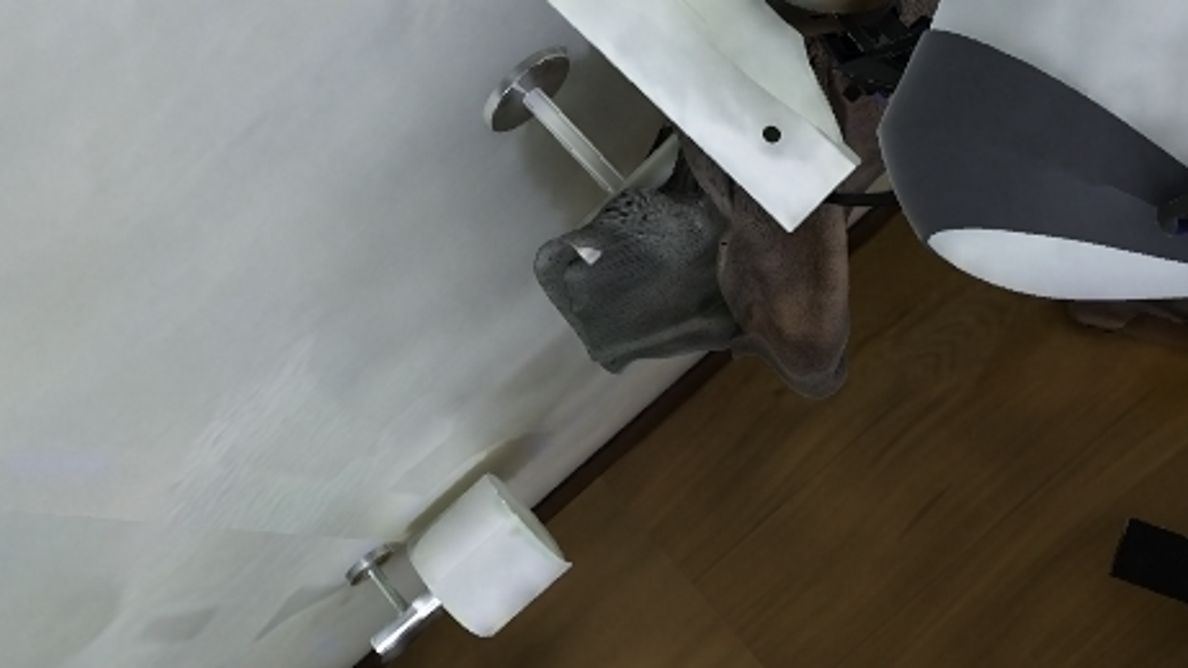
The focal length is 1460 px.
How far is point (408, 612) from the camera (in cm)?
132.7
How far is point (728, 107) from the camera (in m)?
0.55
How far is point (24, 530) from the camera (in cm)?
76.6
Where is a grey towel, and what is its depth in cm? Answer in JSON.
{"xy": [648, 318], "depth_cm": 87.6}
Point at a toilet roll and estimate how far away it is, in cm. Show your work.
Location: (508, 550)
Opposite edges: (445, 511), (528, 604)
Size in pixels = sqrt((528 - 445)^2 + (604 - 511)^2) = 125 px
Real size ≈ 11.8 cm
Distance = focal length * real size / size in pixels = 1460 * 11.8 / 125 = 137.8 cm
